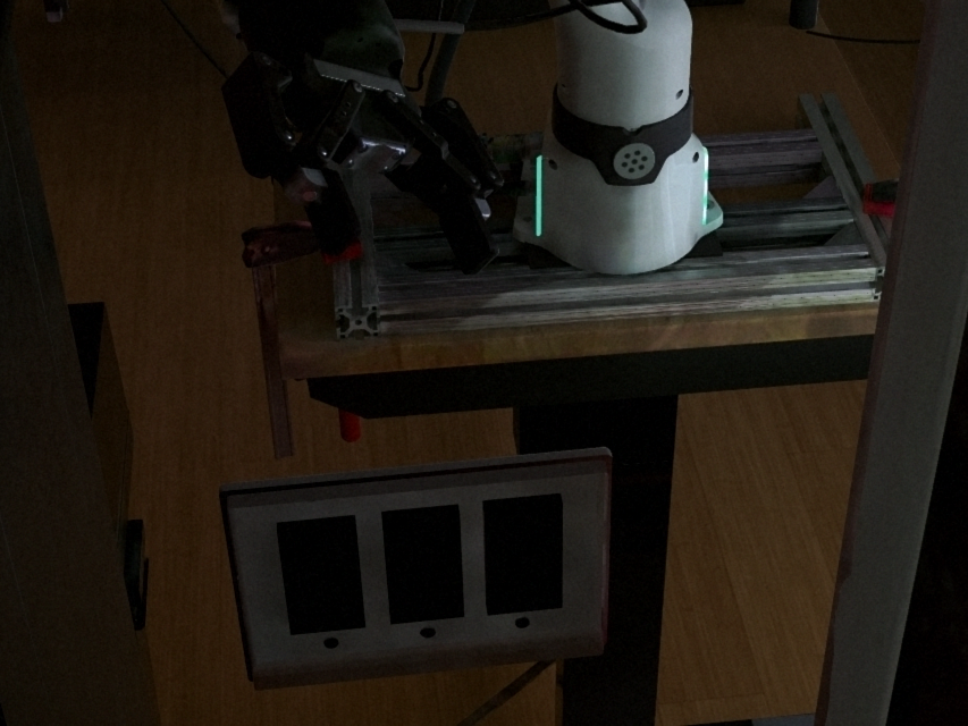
(1) How wide does the light switch plate near (482, 584) measure? (Unit: inches)
Solution: about 6.8 inches
